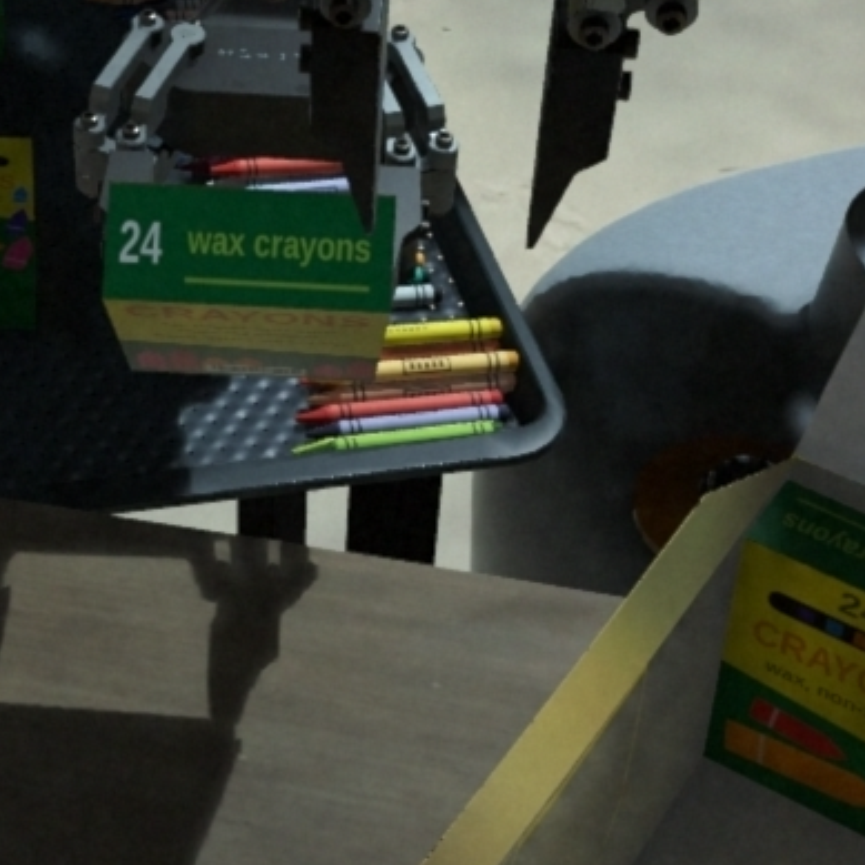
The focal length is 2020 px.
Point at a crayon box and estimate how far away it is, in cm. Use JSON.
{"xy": [207, 245], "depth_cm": 47.5}
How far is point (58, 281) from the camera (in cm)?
85.9
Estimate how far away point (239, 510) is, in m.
1.184
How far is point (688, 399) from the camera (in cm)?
95.7
